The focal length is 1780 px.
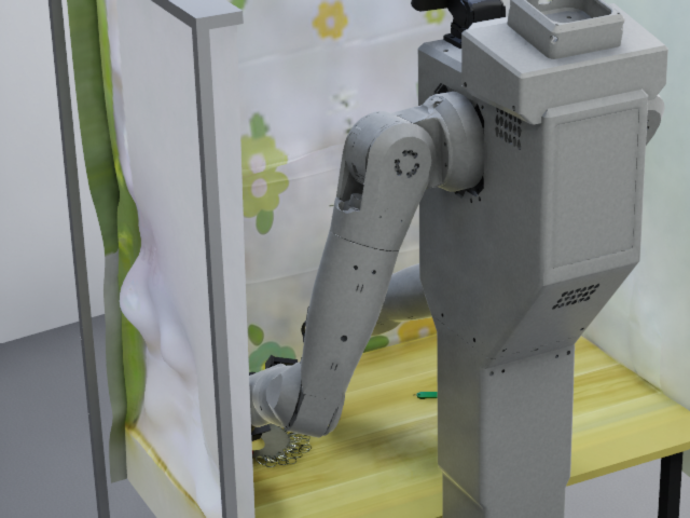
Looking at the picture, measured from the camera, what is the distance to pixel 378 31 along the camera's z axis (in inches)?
139.63

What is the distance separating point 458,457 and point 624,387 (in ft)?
2.382

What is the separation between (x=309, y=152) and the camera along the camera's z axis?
3570 millimetres

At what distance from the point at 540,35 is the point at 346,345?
57.1cm

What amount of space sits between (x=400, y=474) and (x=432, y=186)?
0.795m

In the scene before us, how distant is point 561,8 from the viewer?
8.822 feet

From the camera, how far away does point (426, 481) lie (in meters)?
3.344

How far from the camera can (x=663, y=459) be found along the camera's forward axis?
3532mm

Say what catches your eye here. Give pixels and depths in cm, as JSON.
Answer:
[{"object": "grey keyring rack", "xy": [276, 435], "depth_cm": 349.7}]

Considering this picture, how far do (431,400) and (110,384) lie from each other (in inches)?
25.66

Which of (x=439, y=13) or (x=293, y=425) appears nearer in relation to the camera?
(x=293, y=425)

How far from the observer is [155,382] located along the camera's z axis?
343.8cm

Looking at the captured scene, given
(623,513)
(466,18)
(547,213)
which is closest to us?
(547,213)

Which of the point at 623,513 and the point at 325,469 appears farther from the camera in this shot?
the point at 623,513

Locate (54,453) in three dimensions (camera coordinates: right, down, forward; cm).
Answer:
(-80.5, 53.9, 492.3)

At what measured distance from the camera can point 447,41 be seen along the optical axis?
286.2cm

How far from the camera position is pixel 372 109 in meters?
3.591

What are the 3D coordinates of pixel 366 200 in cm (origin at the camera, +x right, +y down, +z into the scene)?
(3.2, -9.0, 270.8)
